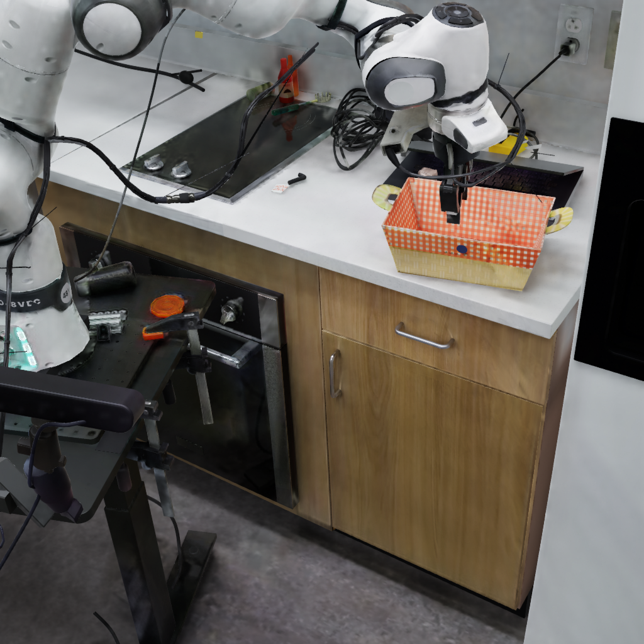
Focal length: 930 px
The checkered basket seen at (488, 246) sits 4.9ft from the camera.
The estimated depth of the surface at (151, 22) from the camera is 3.7ft.
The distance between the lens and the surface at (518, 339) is 5.1ft.
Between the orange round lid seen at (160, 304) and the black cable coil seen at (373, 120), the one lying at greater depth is the black cable coil.
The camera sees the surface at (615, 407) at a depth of 4.3ft.
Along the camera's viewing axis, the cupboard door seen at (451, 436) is 5.8ft out.
